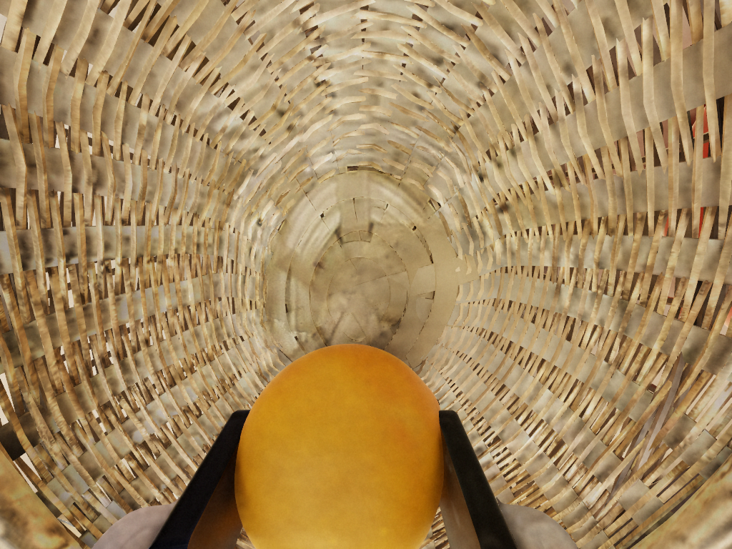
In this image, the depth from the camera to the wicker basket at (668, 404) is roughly 7.0 cm.
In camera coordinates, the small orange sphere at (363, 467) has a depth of 6.2 cm.
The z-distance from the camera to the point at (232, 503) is 6.9 cm.
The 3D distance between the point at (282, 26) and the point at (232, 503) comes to 10.6 cm.
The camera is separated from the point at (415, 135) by 8.0 cm.
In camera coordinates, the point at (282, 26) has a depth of 6.3 cm.
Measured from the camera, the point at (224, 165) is 8.2 cm away.
